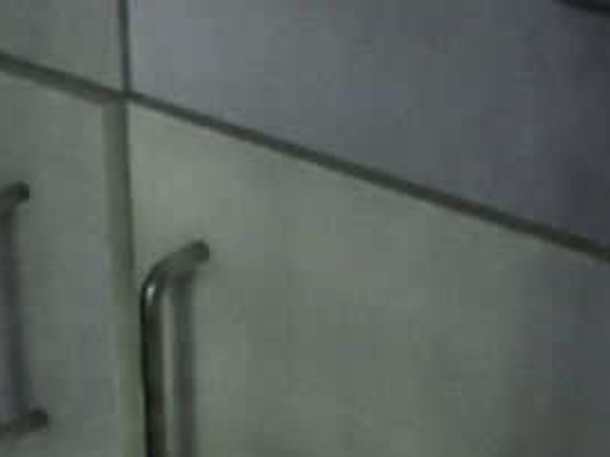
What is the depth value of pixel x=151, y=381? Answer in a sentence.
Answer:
Seen from the camera, pixel x=151, y=381 lies at a depth of 20.4 inches.
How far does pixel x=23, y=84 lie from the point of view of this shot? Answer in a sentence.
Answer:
By my estimate, pixel x=23, y=84 is 21.4 inches from the camera.
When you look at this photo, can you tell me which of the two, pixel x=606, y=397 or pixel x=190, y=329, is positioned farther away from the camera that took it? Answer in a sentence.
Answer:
Ranking pixel x=606, y=397 and pixel x=190, y=329 by depth, the farther comes out as pixel x=190, y=329.
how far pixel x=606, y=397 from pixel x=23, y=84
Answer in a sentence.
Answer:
The distance separating pixel x=606, y=397 and pixel x=23, y=84 is roughly 9.7 inches.
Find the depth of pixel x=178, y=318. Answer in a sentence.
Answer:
The scene depth at pixel x=178, y=318 is 21.4 inches.
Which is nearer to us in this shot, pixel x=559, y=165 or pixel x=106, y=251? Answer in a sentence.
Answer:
When pixel x=559, y=165 and pixel x=106, y=251 are compared by distance to the camera, the closer is pixel x=559, y=165.
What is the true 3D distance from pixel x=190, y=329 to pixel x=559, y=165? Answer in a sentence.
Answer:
The Euclidean distance from pixel x=190, y=329 to pixel x=559, y=165 measures 7.1 inches.
